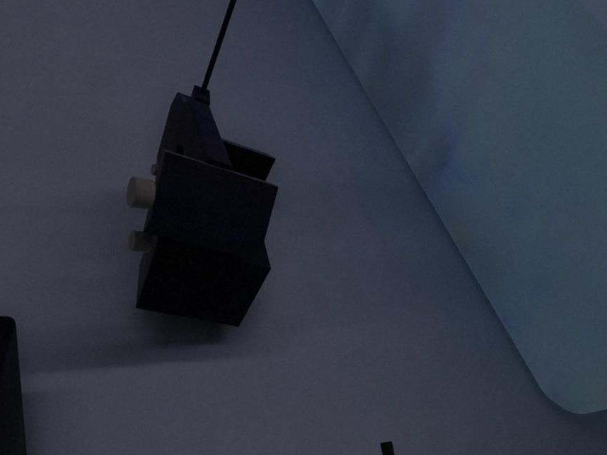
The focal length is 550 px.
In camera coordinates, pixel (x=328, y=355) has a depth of 216 mm.
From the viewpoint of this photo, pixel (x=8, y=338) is 136 mm away.
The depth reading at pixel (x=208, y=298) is 181 mm.
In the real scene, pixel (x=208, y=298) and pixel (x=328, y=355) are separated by 61 mm, point to point.
